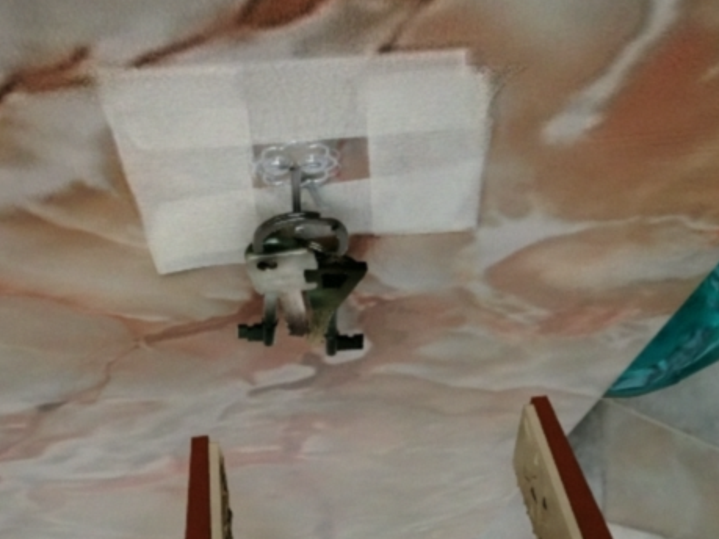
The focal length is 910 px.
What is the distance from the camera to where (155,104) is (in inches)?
8.97

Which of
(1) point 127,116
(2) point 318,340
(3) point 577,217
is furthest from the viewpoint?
(2) point 318,340

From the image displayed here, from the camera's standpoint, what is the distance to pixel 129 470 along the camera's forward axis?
51.8 centimetres

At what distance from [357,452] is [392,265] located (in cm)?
24.9

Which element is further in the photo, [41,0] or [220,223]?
[220,223]

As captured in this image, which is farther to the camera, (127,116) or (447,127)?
(447,127)

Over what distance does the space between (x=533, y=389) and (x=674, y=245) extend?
15.9cm

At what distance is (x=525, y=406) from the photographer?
0.650ft

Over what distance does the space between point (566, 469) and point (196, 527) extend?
0.244ft

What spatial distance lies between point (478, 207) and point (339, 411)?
20.5cm

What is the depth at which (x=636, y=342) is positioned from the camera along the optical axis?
1.431 feet

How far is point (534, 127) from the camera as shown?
0.259 metres

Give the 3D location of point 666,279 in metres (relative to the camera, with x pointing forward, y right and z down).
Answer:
(0.372, 0.126, 0.004)

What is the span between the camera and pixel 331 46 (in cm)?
21.6

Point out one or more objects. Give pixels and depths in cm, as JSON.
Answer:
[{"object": "key ring", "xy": [270, 260], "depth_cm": 29.2}]

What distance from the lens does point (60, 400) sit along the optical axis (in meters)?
0.405

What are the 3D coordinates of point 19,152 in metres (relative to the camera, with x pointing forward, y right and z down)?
(0.239, -0.089, -0.031)

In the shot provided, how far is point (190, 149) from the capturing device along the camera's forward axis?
0.247 m
